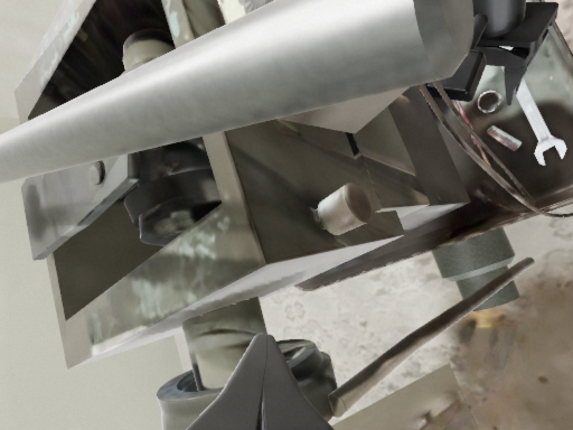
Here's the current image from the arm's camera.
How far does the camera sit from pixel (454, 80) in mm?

375

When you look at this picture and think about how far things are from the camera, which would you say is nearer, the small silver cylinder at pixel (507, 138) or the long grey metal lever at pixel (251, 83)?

long grey metal lever

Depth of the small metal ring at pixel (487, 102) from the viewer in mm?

523

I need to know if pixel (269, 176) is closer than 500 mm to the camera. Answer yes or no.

Yes

